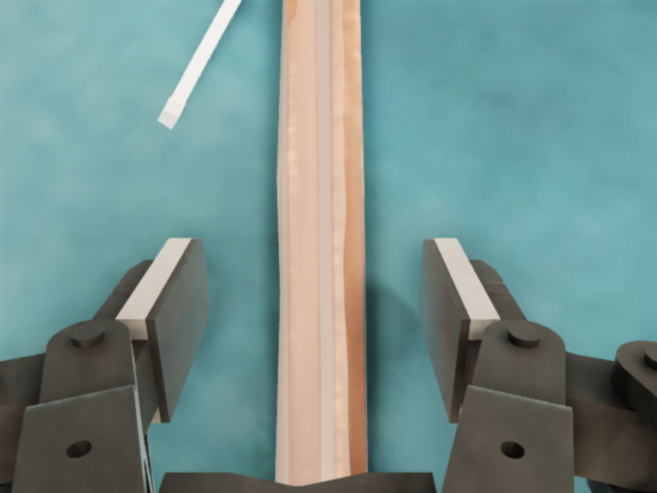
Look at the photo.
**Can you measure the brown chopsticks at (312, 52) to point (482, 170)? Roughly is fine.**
Around 6 centimeters

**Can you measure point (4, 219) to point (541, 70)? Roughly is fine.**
Around 15 centimeters

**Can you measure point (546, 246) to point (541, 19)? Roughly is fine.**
Around 7 centimeters

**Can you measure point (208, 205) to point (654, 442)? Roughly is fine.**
Around 11 centimeters

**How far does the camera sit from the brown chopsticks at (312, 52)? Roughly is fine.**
Around 15 centimeters

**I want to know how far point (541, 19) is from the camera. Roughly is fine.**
Around 17 centimeters

